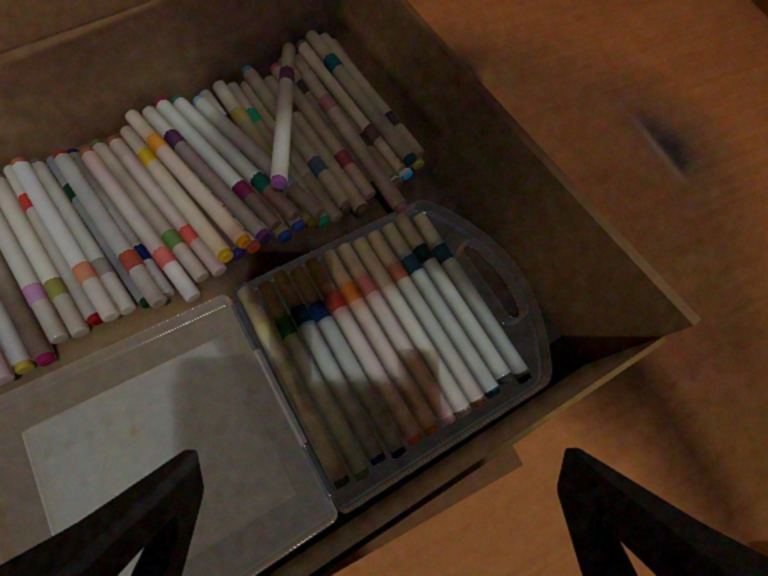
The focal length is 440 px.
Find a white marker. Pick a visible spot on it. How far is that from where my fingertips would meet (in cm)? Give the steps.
Where the fingertips would meet: pixel (377, 469), depth ≈ 10.9 cm
White marker: pixel (350, 328), depth ≈ 26.0 cm
Forward = object depth − fingertip depth = 26.0 − 10.9 = 15.1 cm
Right of the fingertips ≈ -1.0 cm
Down from the fingertips ≈ -2.1 cm
Distance = √(forward² + right² + down²) = √(15.1² + (-1.0)² + (-2.1)²) = 15.3 cm
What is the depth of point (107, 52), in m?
0.261
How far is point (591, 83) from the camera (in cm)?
102.9
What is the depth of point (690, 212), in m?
0.916
